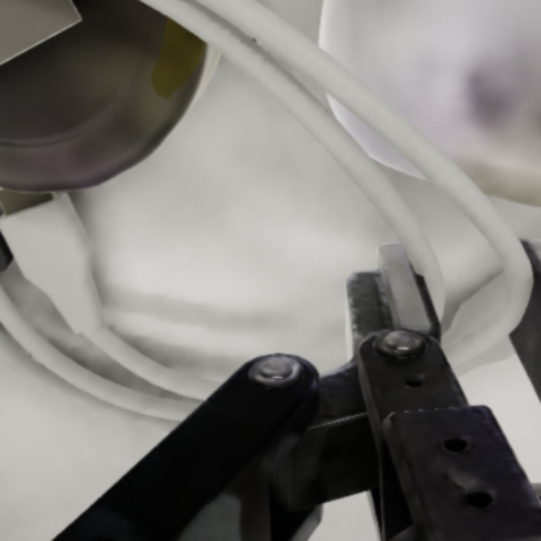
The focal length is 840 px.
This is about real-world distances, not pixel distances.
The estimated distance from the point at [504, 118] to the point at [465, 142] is 7 mm.
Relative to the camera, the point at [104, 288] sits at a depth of 198 mm.
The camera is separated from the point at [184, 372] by 207 mm.
